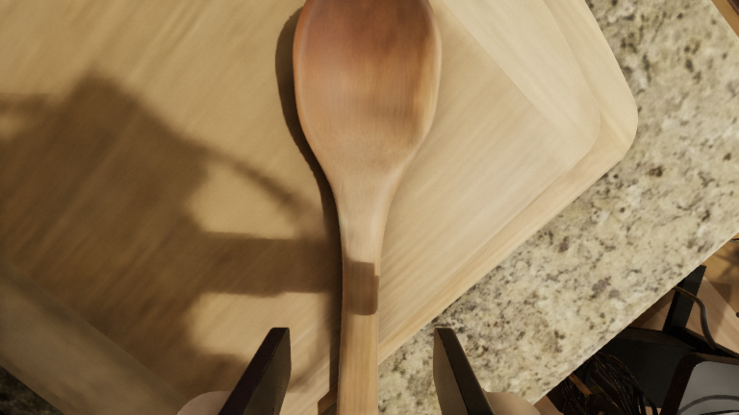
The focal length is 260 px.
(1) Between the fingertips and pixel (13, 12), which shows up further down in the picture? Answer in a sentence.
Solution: In the picture, the fingertips appear further down.
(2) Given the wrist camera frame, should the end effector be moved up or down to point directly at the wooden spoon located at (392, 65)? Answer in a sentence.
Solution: For the fingers to point right at the wooden spoon located at (392, 65), the wrist-cam view says move up.
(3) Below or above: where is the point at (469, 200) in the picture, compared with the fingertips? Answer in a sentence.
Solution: In the picture, the point at (469, 200) is above the fingertips.
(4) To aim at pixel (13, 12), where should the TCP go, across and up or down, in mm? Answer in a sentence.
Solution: In the plane normal to the approach direction, the tool must move to align with pixel (13, 12) by 182 millimeters left and 151 millimeters up.
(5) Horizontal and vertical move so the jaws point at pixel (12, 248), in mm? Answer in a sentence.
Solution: The in-plane displacement between the gripper axis and pixel (12, 248) amounts to 207 millimeters left and 24 millimeters up.
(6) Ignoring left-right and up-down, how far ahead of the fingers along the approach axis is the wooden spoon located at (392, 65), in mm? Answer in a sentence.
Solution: The fingertips would draw even with the wooden spoon located at (392, 65) after a forward move of 36 millimeters.
